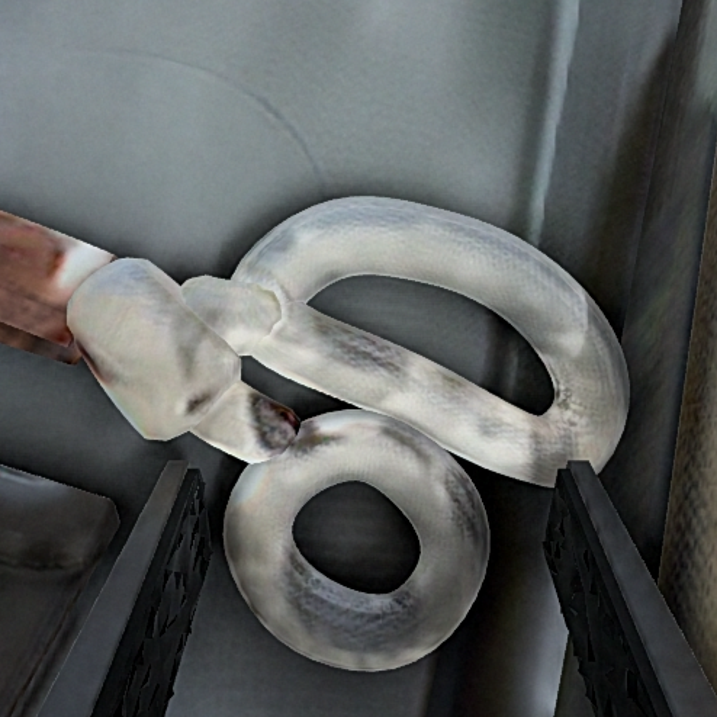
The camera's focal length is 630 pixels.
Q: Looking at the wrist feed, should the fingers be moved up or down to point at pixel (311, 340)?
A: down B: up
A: B
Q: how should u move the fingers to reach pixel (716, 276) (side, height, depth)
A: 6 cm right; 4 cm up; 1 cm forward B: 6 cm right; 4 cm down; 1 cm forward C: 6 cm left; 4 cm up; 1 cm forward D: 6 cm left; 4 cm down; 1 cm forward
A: A
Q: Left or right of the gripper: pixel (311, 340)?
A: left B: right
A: A
